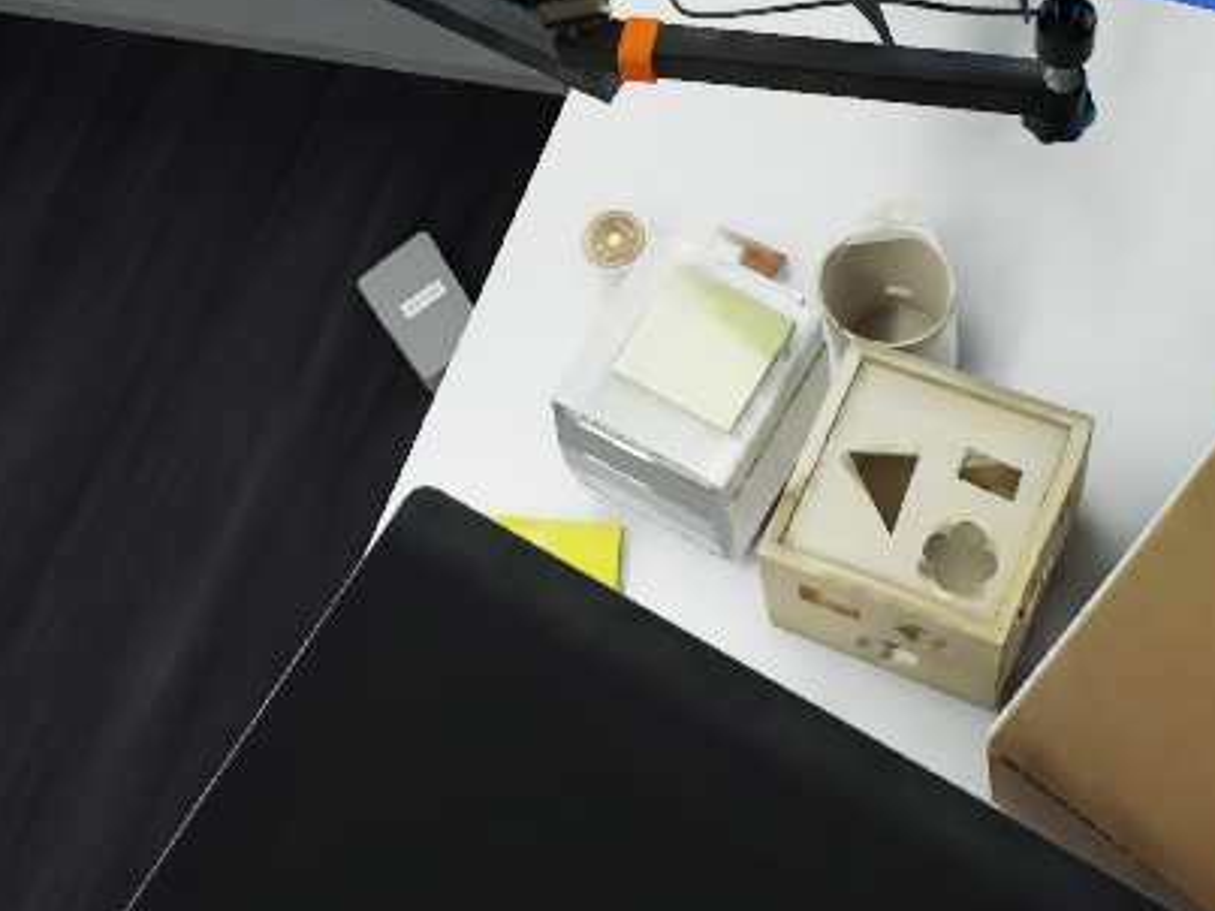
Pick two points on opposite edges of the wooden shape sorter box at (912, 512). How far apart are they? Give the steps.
Physical size ≈ 15.9 cm
Edge pixels: (796, 466), (1051, 568)
Size in the image = √((1051 − 796)² + (568 − 466)²) = 275 px
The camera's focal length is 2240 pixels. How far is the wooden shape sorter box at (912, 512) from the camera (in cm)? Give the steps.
Depth = focal length × physical size ÷ size in the image = 2240 × 15.9 ÷ 275 = 129.5 cm
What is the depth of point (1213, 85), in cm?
143.6
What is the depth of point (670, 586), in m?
1.369
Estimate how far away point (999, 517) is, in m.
1.212
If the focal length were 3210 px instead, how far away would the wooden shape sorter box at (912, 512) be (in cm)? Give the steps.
Depth = focal length × physical size ÷ size in the image = 3210 × 15.9 ÷ 275 = 185.6 cm
